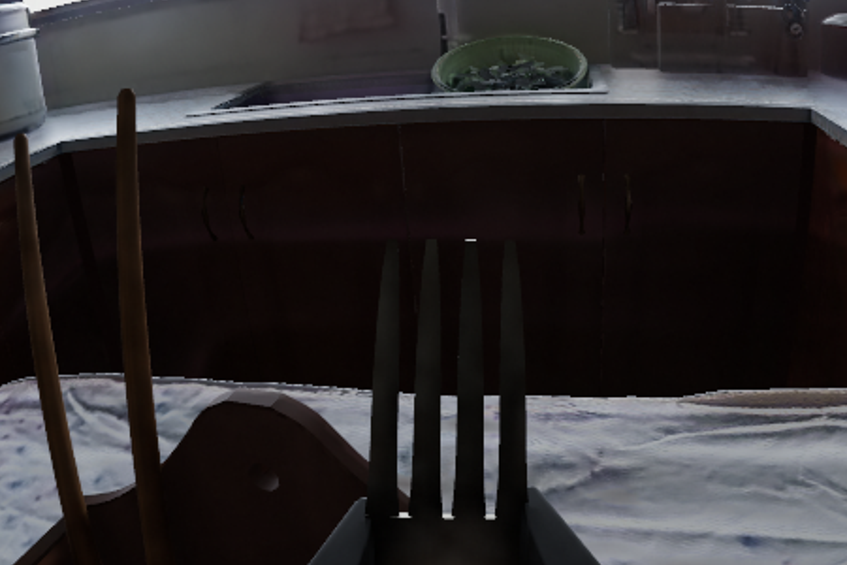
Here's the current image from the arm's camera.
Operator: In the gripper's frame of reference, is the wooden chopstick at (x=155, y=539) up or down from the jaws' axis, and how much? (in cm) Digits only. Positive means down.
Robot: 3.3
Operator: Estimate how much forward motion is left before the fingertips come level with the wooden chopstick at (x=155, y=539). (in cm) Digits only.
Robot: 2.4
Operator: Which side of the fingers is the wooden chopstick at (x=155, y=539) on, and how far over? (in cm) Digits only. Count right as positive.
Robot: -6.4
